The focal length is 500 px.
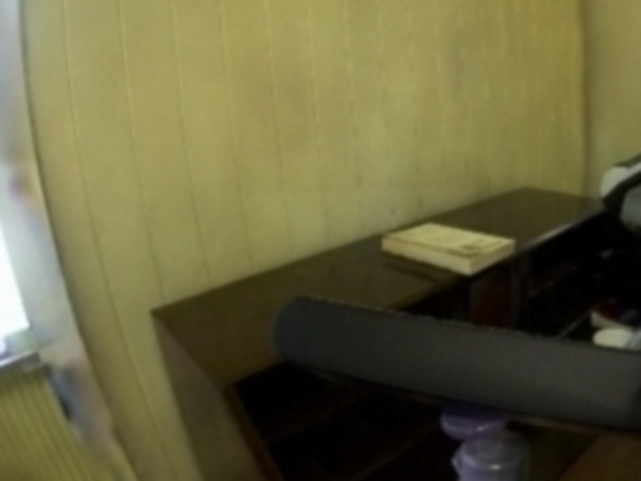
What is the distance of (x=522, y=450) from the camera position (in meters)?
0.173

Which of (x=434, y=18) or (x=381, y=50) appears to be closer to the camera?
(x=381, y=50)

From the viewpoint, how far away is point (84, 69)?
644 mm

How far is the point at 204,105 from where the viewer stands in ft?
2.503

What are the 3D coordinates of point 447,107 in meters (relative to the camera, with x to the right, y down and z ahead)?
(0.283, -0.303, 1.070)

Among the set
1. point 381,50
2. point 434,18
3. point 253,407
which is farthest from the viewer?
point 434,18

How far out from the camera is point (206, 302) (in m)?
0.750

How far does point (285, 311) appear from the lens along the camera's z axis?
208 mm

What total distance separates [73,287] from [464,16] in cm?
98.8

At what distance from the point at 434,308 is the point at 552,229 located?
32.8 cm

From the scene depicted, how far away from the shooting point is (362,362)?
0.184 metres

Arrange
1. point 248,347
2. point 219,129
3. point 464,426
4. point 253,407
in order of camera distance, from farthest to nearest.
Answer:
point 219,129
point 253,407
point 248,347
point 464,426

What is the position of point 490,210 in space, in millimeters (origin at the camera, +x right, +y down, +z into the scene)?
(380, -69, 1065)

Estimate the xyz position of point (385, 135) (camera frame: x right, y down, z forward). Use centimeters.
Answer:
(12.9, -21.3, 98.4)

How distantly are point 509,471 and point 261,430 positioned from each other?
1.654 feet

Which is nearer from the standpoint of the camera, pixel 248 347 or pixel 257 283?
pixel 248 347

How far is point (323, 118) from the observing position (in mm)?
894

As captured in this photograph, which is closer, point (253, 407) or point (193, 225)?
point (253, 407)

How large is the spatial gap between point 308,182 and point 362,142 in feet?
0.469

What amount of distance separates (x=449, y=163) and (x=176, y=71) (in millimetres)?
655

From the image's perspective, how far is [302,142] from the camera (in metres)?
0.879

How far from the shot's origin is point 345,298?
2.325 feet

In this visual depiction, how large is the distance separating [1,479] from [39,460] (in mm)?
89
